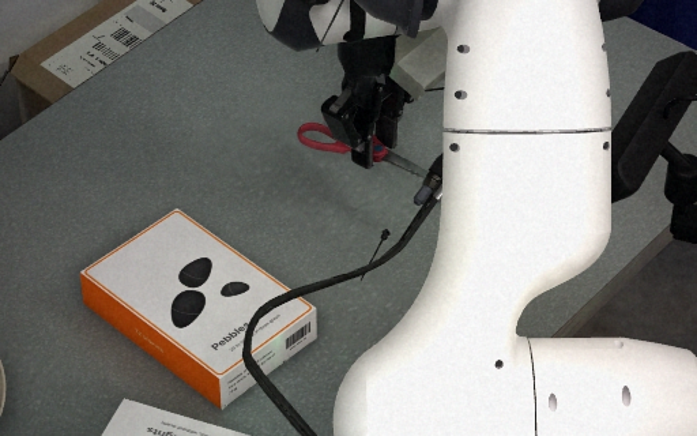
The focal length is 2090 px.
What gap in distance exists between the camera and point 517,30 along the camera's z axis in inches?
51.78

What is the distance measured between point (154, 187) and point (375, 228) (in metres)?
0.232

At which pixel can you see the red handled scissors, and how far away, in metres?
[396,161], 2.062 metres

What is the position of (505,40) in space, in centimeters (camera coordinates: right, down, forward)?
(9.9, -11.2, 131.7)

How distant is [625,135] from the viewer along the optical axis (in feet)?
5.046

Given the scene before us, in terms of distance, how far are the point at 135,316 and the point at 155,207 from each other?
193 millimetres

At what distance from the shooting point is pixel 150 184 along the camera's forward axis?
213.1 centimetres

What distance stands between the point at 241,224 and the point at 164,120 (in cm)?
18.0

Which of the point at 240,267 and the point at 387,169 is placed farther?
the point at 387,169

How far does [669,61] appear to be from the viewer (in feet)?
5.298

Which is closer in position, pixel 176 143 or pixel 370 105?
pixel 370 105

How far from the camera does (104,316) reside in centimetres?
199.1

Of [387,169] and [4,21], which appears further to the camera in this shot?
[4,21]

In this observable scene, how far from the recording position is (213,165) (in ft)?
7.064

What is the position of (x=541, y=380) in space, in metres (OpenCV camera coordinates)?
(0.124, 0.105, 1.340)

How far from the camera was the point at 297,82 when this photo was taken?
7.384 ft

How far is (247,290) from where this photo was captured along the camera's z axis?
1.964 meters

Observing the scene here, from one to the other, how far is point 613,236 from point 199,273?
1.377 feet
